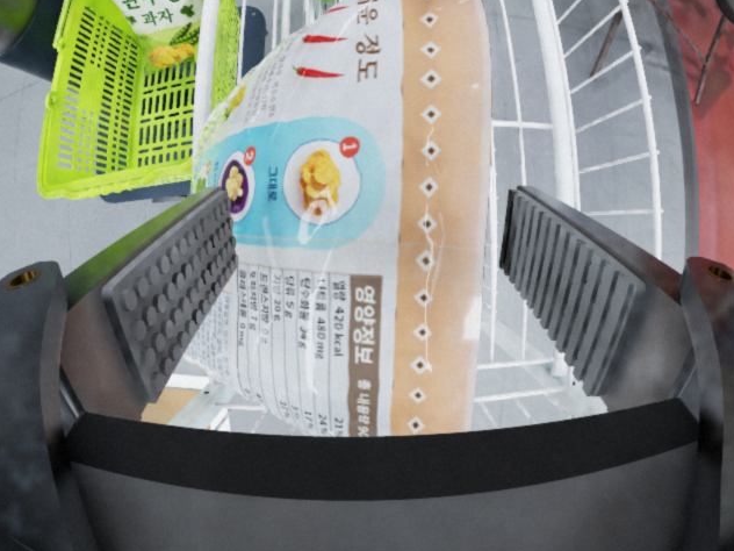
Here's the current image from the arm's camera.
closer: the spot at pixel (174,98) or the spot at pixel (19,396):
the spot at pixel (19,396)
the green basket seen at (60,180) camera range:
37.9 cm
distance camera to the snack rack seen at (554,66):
21.8 cm
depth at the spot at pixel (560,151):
22.7 cm
